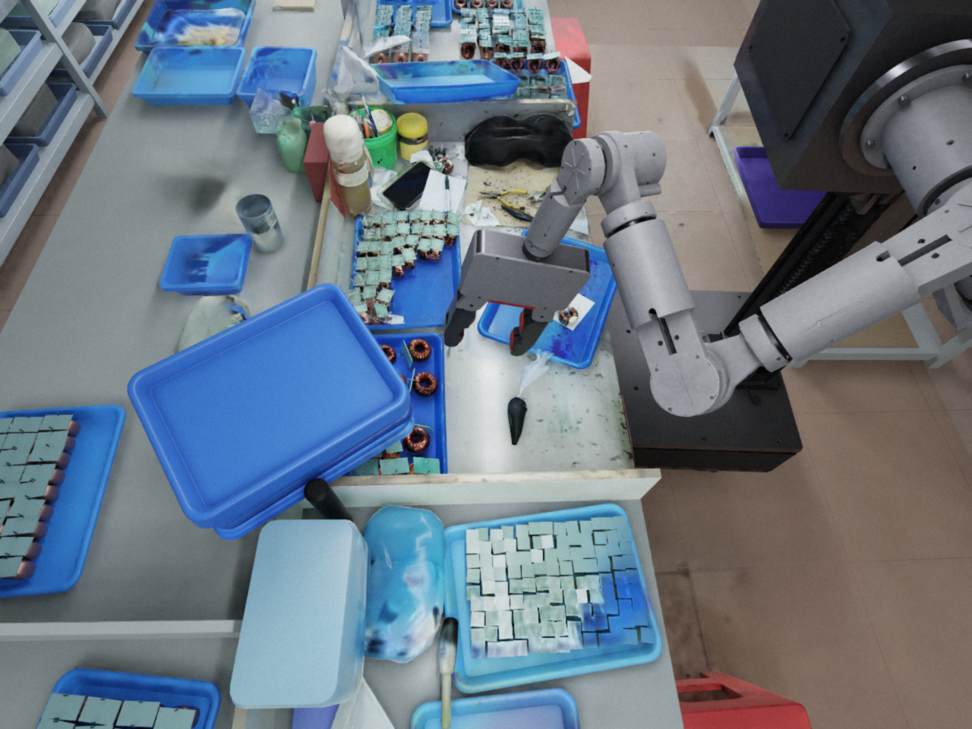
Prompt: To pick up the storage box, how wide is it across? Round it.
Response: About 17 cm

Prompt: which of the blue plastic bag at (414, 548) and the cup does the camera see from farther away
Response: The cup

Prompt: Say which is more distant from the camera: the black bag at (542, 140) or the storage box.
Response: The black bag

